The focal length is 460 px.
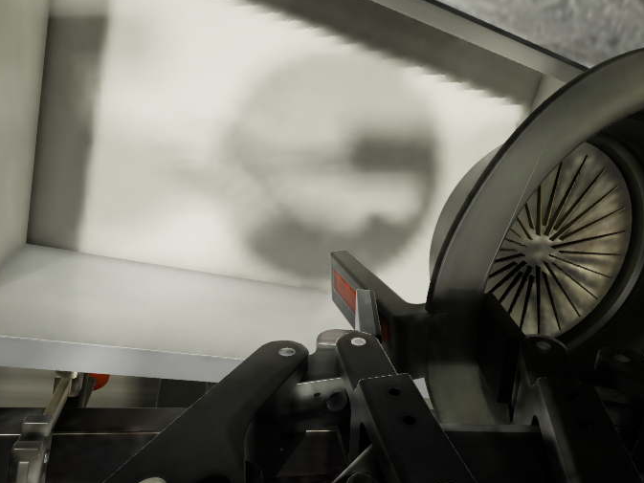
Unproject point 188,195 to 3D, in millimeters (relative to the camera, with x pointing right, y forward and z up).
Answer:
(-111, 398, 39)

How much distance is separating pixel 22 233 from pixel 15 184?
0.05 m

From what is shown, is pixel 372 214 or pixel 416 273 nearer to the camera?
pixel 372 214

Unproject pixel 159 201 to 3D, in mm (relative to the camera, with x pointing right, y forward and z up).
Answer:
(-134, 394, 33)

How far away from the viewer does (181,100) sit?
37.5 centimetres

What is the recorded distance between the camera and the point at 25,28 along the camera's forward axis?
305 millimetres

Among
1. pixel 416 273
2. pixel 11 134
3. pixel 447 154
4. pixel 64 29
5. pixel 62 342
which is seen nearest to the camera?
pixel 62 342

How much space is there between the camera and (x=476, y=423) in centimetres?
16.6

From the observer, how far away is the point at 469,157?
0.44 m

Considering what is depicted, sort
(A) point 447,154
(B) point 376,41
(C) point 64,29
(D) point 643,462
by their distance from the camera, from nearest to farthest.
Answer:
(D) point 643,462 → (C) point 64,29 → (B) point 376,41 → (A) point 447,154

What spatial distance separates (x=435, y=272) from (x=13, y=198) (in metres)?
0.32

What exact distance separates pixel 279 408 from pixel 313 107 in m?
0.33

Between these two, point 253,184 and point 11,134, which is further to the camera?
point 253,184

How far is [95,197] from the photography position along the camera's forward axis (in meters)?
0.38

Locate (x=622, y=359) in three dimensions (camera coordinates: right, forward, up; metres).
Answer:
(0.077, 0.110, -0.030)

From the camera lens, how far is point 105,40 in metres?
0.35

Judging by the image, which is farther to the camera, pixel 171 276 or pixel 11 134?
pixel 171 276

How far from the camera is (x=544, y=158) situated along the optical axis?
5.53 inches

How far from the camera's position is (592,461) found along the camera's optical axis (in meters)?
0.07

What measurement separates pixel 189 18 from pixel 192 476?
1.174 feet

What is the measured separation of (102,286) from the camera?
344 mm

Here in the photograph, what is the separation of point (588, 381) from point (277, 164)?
12.96 inches

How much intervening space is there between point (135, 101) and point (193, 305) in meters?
0.16
